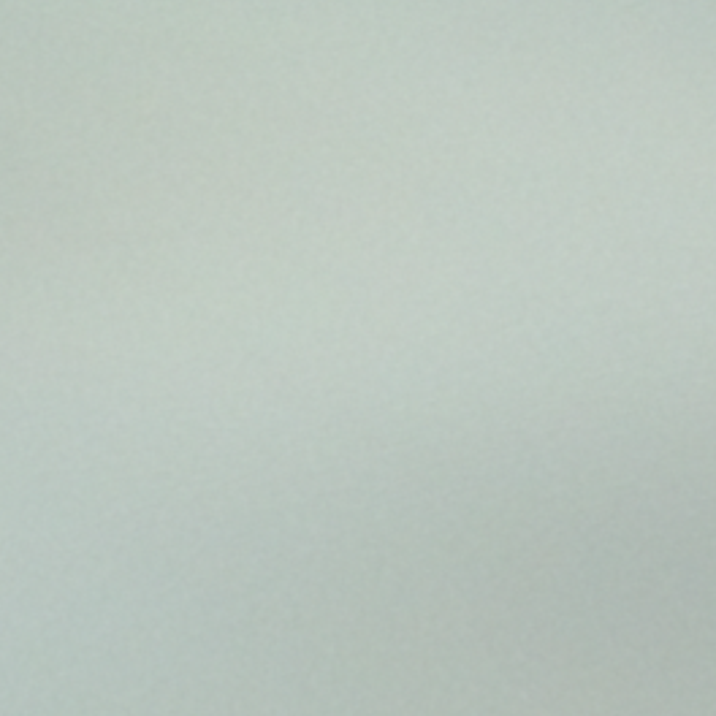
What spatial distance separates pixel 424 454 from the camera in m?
0.609

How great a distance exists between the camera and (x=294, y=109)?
0.682 meters

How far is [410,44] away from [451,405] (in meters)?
0.090

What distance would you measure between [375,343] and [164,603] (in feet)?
0.200

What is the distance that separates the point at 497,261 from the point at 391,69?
4.9 centimetres

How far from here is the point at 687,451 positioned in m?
0.615

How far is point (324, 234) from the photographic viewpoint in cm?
65.3

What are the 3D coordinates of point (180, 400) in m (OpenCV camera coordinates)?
(-0.016, 0.004, 0.616)

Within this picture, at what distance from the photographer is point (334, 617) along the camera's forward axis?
0.578 m

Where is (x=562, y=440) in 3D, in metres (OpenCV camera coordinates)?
(0.019, 0.008, 0.615)

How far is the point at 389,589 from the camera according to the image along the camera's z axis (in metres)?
0.584

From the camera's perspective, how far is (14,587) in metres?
0.578

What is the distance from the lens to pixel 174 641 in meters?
0.571

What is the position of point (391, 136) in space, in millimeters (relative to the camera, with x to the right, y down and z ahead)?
(3, -22, 678)

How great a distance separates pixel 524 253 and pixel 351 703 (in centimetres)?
10.0

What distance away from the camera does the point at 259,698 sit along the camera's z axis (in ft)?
1.847
